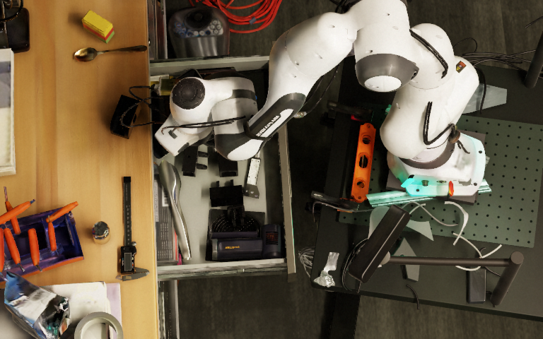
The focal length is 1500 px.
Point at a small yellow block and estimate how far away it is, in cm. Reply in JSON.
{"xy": [98, 24], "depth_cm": 343.1}
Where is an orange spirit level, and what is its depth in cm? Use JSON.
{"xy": [364, 132], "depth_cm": 350.5}
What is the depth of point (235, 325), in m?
4.23
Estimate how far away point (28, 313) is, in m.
3.12
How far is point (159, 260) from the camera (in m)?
3.44
